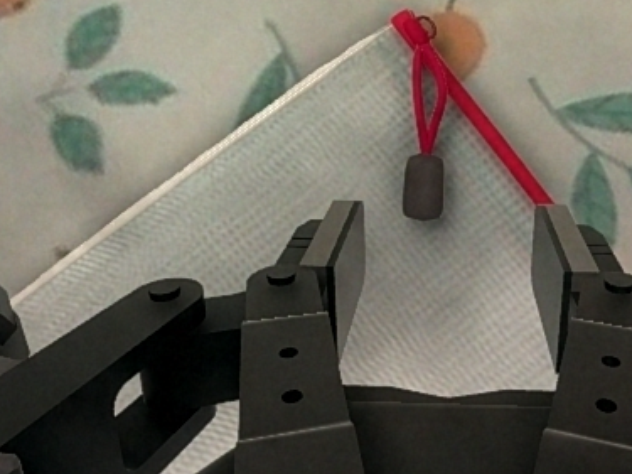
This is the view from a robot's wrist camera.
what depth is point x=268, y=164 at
About 0.220 m.
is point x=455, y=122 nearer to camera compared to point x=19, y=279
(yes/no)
yes
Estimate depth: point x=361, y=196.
Roughly 0.217 m from the viewpoint.
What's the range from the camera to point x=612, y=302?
It's about 0.102 m away.
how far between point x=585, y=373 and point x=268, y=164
I'd say 0.154 m.
